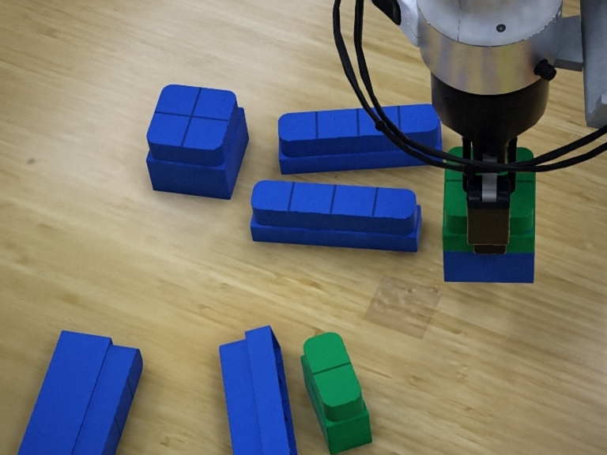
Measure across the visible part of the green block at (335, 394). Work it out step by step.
Physical size: about 8.4 cm
Edge pixels: (314, 336), (355, 447)
Size in the image = sqrt((355 - 314)^2 + (447 - 336)^2) = 118 px
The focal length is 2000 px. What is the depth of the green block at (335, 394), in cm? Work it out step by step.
Depth = focal length * physical size / size in the image = 2000 * 8.4 / 118 = 142.4 cm
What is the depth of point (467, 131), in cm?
126.1
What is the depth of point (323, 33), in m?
1.642
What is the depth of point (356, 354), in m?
1.453
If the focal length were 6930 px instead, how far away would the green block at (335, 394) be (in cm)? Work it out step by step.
Depth = focal length * physical size / size in the image = 6930 * 8.4 / 118 = 493.3 cm
